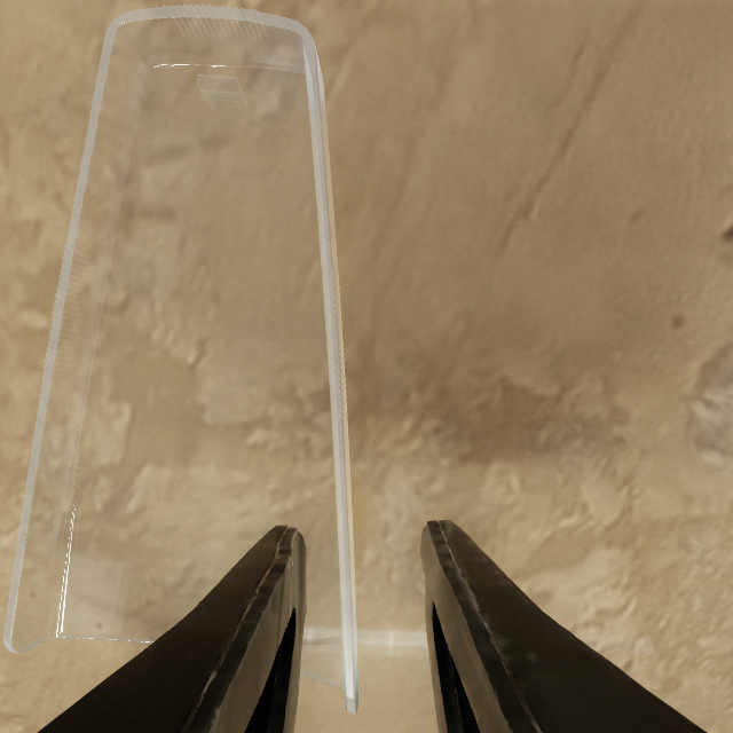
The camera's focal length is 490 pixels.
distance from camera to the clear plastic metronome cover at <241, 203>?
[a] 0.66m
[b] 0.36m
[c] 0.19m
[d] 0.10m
[d] 0.10m
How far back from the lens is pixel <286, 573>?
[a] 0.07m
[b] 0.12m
[a] 0.07m
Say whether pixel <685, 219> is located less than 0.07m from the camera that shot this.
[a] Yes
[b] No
[b] No
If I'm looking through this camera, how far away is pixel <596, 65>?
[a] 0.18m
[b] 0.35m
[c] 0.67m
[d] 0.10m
[d] 0.10m
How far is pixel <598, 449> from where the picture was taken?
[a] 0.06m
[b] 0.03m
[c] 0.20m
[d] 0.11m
[d] 0.11m
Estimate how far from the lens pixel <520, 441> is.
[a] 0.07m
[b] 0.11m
[b] 0.11m
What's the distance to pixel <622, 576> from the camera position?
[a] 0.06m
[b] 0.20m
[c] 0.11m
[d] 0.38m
[c] 0.11m
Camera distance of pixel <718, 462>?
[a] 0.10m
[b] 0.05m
[a] 0.10m
